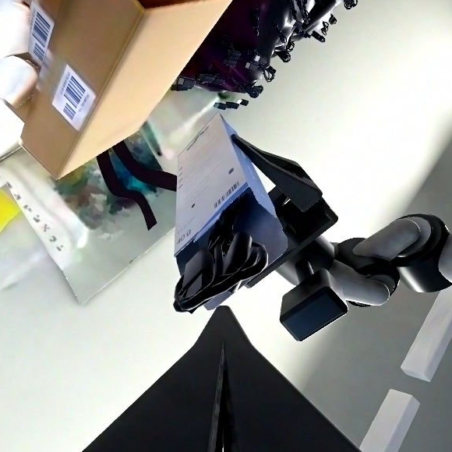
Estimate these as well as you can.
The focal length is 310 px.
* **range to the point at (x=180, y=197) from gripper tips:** 14.6 centimetres
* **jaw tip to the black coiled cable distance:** 2.4 centimetres
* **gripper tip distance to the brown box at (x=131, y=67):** 30.8 centimetres
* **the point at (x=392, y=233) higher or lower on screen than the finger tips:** higher
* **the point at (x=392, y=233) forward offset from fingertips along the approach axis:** 18.1 centimetres
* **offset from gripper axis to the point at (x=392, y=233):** 16.1 centimetres right, 5.0 centimetres down
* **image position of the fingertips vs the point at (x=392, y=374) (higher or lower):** higher
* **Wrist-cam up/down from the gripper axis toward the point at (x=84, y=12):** up
